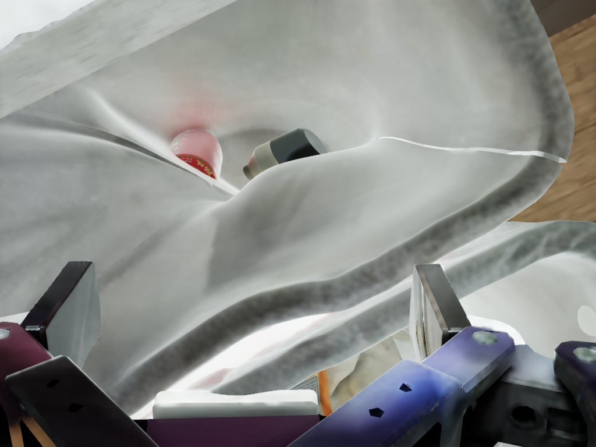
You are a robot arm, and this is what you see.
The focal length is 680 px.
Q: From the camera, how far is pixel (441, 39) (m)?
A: 0.432 m.
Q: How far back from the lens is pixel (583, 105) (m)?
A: 1.052 m.
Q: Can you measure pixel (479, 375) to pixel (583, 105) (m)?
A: 1.033 m.
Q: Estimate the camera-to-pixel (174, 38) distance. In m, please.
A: 0.554 m.
